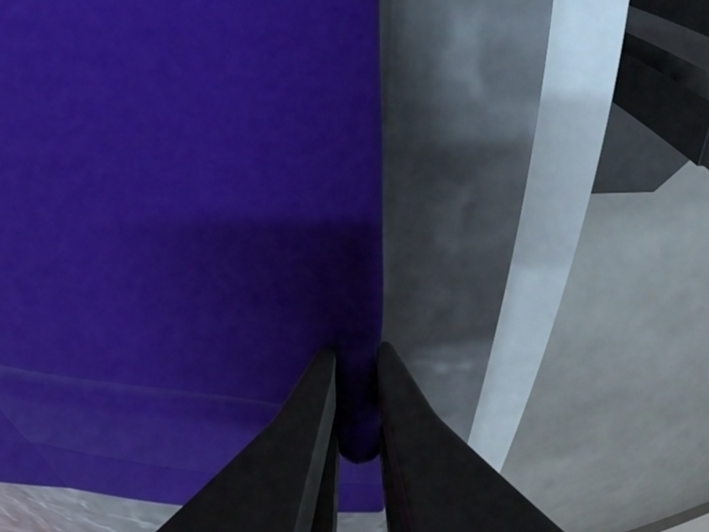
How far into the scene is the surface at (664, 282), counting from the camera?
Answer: Roughly 1.247 meters.
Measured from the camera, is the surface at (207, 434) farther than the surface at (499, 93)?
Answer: Yes.
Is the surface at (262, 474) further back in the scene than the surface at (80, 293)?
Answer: No.
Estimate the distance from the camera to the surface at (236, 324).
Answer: Roughly 0.110 meters.
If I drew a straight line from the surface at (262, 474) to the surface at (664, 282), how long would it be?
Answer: Roughly 1.472 meters.
